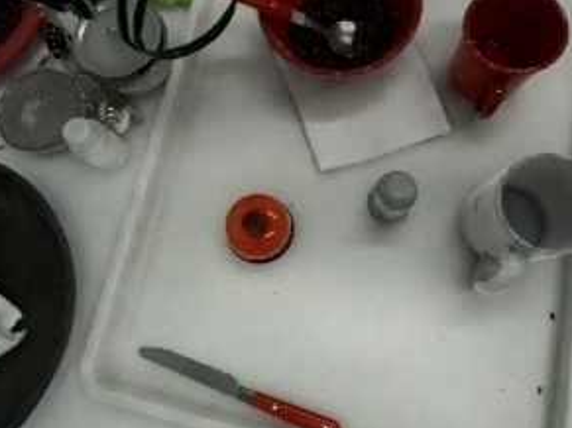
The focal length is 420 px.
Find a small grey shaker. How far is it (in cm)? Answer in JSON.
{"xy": [401, 195], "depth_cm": 36.5}
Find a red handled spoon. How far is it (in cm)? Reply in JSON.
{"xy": [343, 36], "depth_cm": 46.7}
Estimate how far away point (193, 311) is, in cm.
43.0
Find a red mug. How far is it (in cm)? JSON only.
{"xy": [523, 44], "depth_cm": 43.7}
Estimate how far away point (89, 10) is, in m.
0.390
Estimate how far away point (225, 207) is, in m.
0.451
